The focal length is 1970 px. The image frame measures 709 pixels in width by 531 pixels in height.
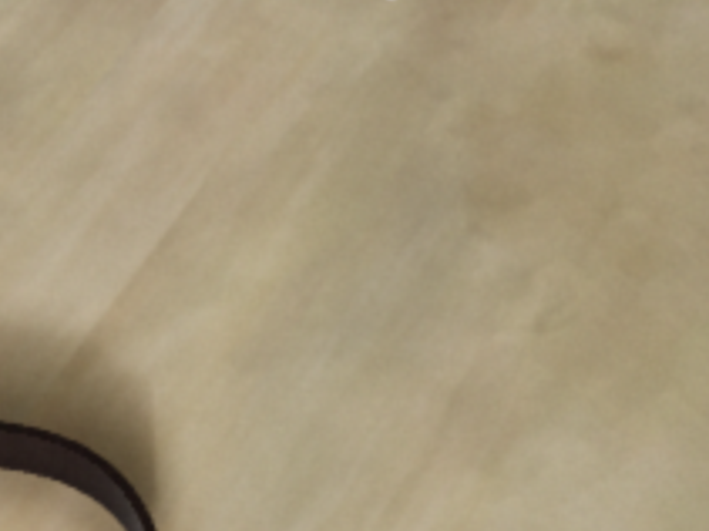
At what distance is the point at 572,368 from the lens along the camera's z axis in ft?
1.101

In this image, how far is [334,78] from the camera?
1.230 feet

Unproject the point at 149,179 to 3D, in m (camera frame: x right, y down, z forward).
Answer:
(-0.037, -0.015, 0.352)

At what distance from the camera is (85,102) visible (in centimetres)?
36.3

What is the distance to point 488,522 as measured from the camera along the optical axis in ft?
1.025

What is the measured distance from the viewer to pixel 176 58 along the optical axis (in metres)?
0.373

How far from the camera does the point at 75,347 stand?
325 mm

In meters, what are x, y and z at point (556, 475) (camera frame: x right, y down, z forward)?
(0.032, 0.034, 0.320)

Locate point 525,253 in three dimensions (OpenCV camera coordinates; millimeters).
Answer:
(30, -2, 352)

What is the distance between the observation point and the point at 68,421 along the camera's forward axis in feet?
1.032

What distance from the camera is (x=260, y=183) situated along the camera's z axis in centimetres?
35.5

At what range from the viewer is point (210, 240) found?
34.4cm
